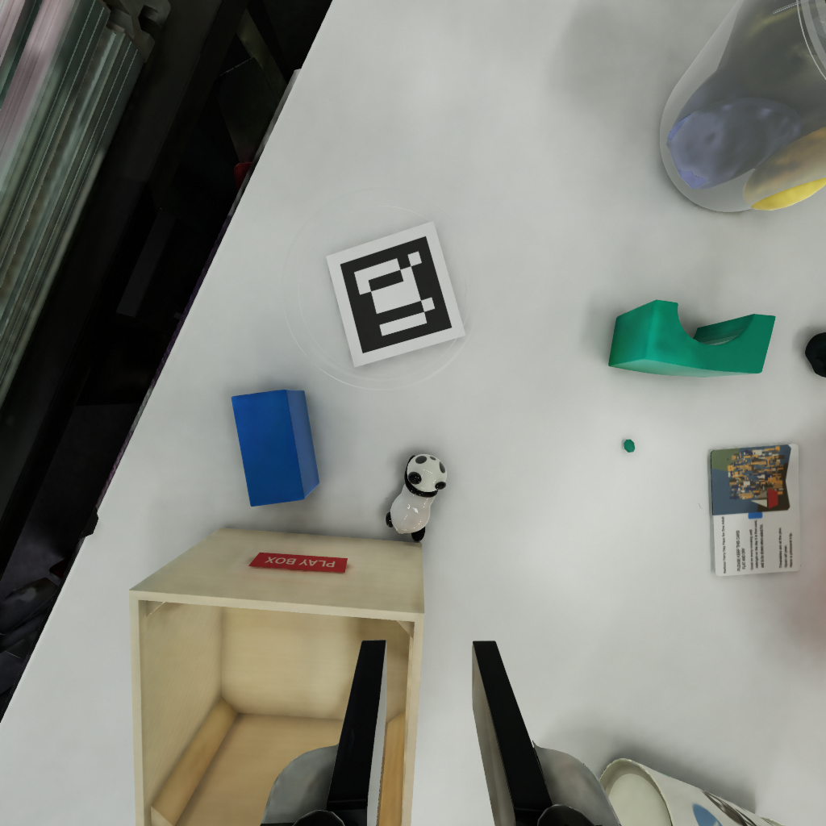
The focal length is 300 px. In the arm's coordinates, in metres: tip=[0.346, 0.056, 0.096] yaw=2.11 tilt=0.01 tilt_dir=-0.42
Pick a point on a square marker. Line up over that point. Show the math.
Square marker: at (394, 298)
Where the gripper would land: (422, 526)
Offset right in the picture ≈ -0.017 m
Offset up in the picture ≈ 0.139 m
Picture right, in the arm's axes = (cos(yaw), sin(yaw)) = (cos(2.11), sin(2.11)) = (-0.513, 0.858)
Picture up, in the arm's axes = (-sin(yaw), cos(yaw)) = (-0.858, -0.513)
Move = offset right · picture right + offset up · picture up = -0.017 · (-0.513, 0.858) + 0.139 · (-0.858, -0.513) = (-0.111, -0.086) m
Target = tip + move = (0.346, 0.056) + (-0.111, -0.086) = (0.235, -0.030) m
Length of the move = √((-0.111)² + (-0.086)²) = 0.140 m
Lined up before the move (within 0.02 m)? 0.140 ≥ 0.02, so no
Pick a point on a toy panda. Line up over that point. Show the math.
Toy panda: at (415, 489)
Where the gripper would land: (422, 526)
Offset right in the picture ≈ -0.004 m
Offset up in the picture ≈ 0.026 m
Picture right, in the arm's axes = (cos(yaw), sin(yaw)) = (cos(2.11), sin(2.11)) = (-0.513, 0.858)
Picture up, in the arm's axes = (-sin(yaw), cos(yaw)) = (-0.858, -0.513)
Move = offset right · picture right + offset up · picture up = -0.004 · (-0.513, 0.858) + 0.026 · (-0.858, -0.513) = (-0.020, -0.017) m
Target = tip + move = (0.346, 0.056) + (-0.020, -0.017) = (0.326, 0.039) m
Length of the move = √((-0.020)² + (-0.017)²) = 0.026 m
Lined up before the move (within 0.02 m)? 0.026 ≥ 0.02, so no
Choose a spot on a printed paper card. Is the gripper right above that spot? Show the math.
Printed paper card: at (741, 498)
Where the gripper would land: (422, 526)
Offset right in the picture ≈ 0.199 m
Offset up in the picture ≈ 0.016 m
Picture right, in the arm's axes = (cos(yaw), sin(yaw)) = (cos(2.11), sin(2.11)) = (-0.513, 0.858)
Picture up, in the arm's axes = (-sin(yaw), cos(yaw)) = (-0.858, -0.513)
Move = offset right · picture right + offset up · picture up = 0.199 · (-0.513, 0.858) + 0.016 · (-0.858, -0.513) = (-0.116, 0.163) m
Target = tip + move = (0.346, 0.056) + (-0.116, 0.163) = (0.230, 0.219) m
Length of the move = √((-0.116)² + 0.163²) = 0.200 m
Lined up (within 0.02 m)? 0.200 ≥ 0.02, so no
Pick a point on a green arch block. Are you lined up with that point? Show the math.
Green arch block: at (727, 351)
Where the gripper would land: (422, 526)
Offset right in the picture ≈ 0.156 m
Offset up in the picture ≈ 0.103 m
Picture right, in the arm's axes = (cos(yaw), sin(yaw)) = (cos(2.11), sin(2.11)) = (-0.513, 0.858)
Picture up, in the arm's axes = (-sin(yaw), cos(yaw)) = (-0.858, -0.513)
Move = offset right · picture right + offset up · picture up = 0.156 · (-0.513, 0.858) + 0.103 · (-0.858, -0.513) = (-0.168, 0.081) m
Target = tip + move = (0.346, 0.056) + (-0.168, 0.081) = (0.178, 0.137) m
Length of the move = √((-0.168)² + 0.081²) = 0.187 m
Lined up (within 0.02 m)? 0.187 ≥ 0.02, so no
